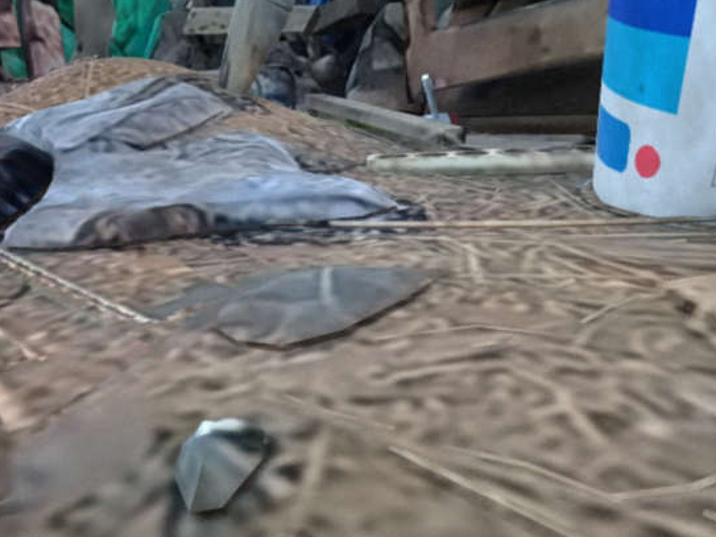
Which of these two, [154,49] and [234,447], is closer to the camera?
[234,447]

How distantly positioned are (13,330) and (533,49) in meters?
0.670

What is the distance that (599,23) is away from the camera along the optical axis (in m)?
0.687

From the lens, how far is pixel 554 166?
0.688m

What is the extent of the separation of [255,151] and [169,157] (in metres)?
0.084

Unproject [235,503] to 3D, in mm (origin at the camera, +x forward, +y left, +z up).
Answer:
(178, 36, -68)

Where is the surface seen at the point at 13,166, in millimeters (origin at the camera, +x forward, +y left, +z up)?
(513, 294, 87)

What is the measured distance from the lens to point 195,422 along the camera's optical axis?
0.719ft

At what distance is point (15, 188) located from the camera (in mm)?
507

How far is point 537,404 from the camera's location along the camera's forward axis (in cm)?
22.5

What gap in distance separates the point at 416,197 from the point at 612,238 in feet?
0.637

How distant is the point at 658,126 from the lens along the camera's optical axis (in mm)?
447

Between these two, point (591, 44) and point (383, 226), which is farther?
point (591, 44)

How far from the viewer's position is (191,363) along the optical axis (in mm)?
264

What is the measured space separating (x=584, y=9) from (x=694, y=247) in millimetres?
410

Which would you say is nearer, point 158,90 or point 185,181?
point 185,181

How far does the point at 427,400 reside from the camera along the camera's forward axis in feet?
0.753
